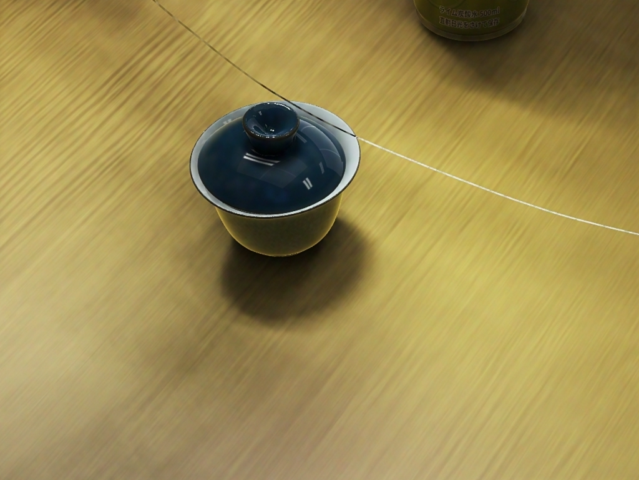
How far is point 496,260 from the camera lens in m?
0.877

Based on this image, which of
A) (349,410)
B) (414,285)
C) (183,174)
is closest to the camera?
(349,410)

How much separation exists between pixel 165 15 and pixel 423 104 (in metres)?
0.169

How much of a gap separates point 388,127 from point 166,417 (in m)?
0.221

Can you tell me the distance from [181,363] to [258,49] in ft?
0.762

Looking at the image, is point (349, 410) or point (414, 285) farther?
point (414, 285)

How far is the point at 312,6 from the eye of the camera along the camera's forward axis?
102.7cm

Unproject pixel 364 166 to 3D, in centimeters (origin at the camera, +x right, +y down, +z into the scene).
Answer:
(2.3, -3.8, 93.0)

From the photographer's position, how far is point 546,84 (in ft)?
3.178

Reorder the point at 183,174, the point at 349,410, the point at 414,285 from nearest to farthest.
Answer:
1. the point at 349,410
2. the point at 414,285
3. the point at 183,174

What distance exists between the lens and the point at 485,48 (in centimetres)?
99.3

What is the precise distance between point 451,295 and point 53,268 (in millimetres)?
198

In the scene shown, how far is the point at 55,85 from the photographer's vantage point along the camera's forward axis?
0.990m

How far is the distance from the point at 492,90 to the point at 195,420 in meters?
0.268

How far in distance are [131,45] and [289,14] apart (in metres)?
0.092

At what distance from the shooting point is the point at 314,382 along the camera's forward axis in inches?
32.62

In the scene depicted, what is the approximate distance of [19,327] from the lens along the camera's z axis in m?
0.863

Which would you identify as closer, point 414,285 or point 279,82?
point 414,285

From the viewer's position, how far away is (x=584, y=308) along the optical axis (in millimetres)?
852

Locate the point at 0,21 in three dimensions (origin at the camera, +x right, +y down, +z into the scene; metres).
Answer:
(-0.184, -0.126, 1.033)

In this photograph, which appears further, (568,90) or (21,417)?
(568,90)

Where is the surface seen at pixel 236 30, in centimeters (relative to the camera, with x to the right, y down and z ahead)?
(-4.7, -11.9, 101.5)

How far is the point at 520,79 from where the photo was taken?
97.2 cm
